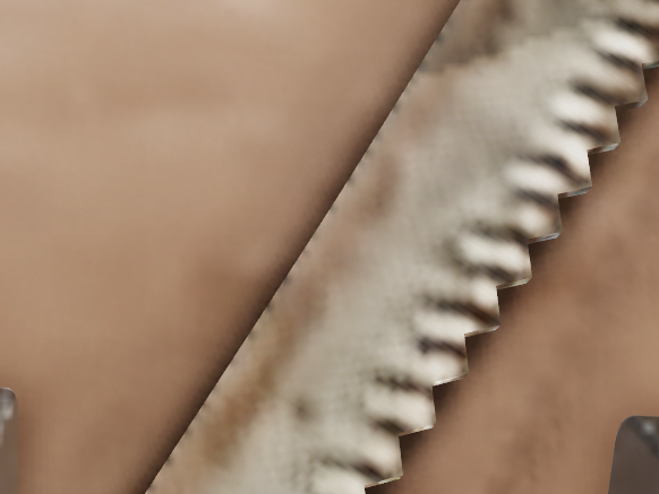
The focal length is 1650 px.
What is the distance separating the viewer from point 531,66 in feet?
0.504

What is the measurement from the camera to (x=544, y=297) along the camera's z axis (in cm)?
15.6

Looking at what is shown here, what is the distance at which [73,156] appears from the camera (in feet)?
0.495

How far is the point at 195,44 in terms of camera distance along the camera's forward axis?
0.517 ft

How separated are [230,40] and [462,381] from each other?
0.040 meters

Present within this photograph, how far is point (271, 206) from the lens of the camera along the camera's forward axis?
15.3cm

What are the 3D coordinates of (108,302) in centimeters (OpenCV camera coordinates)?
(-2.0, 0.5, 14.7)

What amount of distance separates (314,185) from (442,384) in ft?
0.072

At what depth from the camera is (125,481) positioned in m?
0.141

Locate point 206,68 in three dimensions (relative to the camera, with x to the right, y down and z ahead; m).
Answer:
(-0.012, -0.017, 0.157)

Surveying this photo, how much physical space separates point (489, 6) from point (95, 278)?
0.045 meters

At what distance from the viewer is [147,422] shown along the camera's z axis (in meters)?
0.144

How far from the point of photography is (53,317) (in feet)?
0.476
